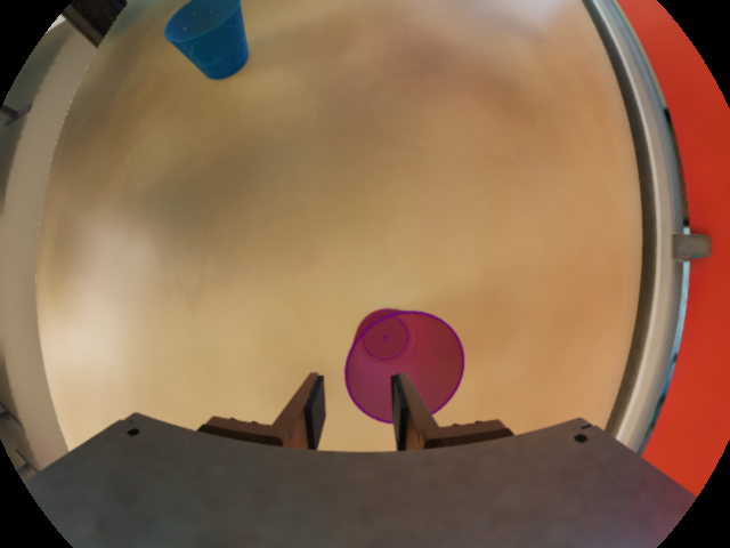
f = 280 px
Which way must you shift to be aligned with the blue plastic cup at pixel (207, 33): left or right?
left
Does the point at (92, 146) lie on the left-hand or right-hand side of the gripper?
left
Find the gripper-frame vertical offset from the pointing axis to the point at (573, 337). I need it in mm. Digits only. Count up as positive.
-16
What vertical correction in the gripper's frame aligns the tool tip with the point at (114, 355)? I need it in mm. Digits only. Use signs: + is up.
-31
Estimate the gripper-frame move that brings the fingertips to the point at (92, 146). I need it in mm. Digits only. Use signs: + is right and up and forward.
(-338, 222, 71)
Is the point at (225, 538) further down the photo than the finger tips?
yes
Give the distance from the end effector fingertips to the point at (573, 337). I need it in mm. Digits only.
283
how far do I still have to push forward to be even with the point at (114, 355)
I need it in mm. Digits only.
77
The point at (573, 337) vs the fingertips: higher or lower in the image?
higher
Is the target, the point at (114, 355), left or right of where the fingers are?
left
